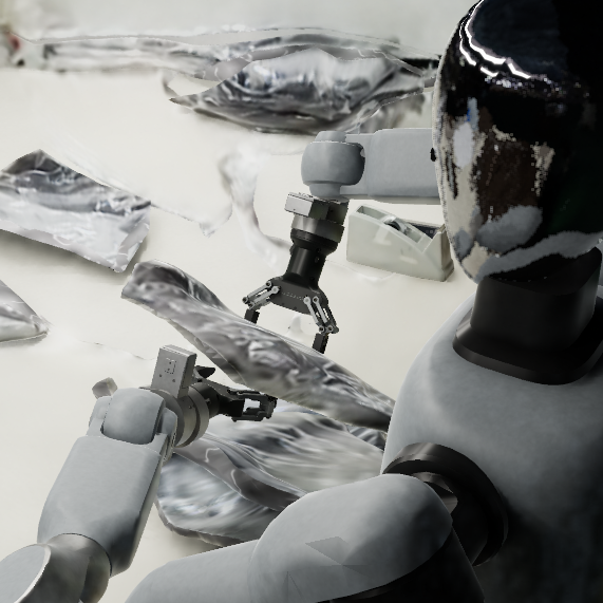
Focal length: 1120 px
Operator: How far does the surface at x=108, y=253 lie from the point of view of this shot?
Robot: approximately 217 cm
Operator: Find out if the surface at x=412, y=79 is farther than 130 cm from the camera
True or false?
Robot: true
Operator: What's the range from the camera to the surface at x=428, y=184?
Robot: approximately 149 cm
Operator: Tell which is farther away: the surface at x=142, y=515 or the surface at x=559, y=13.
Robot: the surface at x=142, y=515
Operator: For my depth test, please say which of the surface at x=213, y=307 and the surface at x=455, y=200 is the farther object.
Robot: the surface at x=213, y=307
